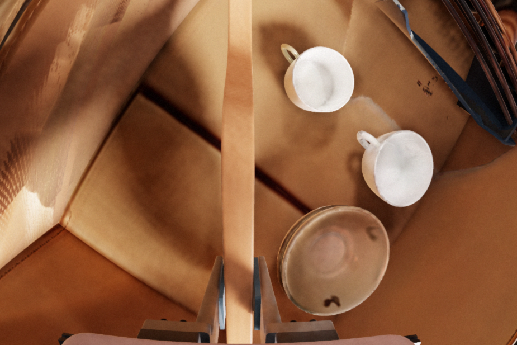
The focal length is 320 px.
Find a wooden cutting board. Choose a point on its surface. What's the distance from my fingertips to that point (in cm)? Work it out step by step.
Where the fingertips would meet: at (240, 272), depth ≈ 19.0 cm
Wooden cutting board: at (235, 205), depth ≈ 14.3 cm
Ahead = object depth − fingertip depth = 14.3 − 19.0 = -4.7 cm
Right of the fingertips ≈ -0.2 cm
Down from the fingertips ≈ -4.1 cm
Straight-line distance = √(ahead² + right² + down²) = √((-4.7)² + (-0.2)² + (-4.1)²) = 6.2 cm
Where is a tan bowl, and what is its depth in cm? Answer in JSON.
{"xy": [318, 276], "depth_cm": 36.7}
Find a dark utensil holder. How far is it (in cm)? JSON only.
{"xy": [512, 51], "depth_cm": 23.4}
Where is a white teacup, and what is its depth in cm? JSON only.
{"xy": [397, 164], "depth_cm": 38.4}
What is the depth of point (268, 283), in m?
0.156
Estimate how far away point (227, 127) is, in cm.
14.0
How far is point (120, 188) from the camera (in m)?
0.343
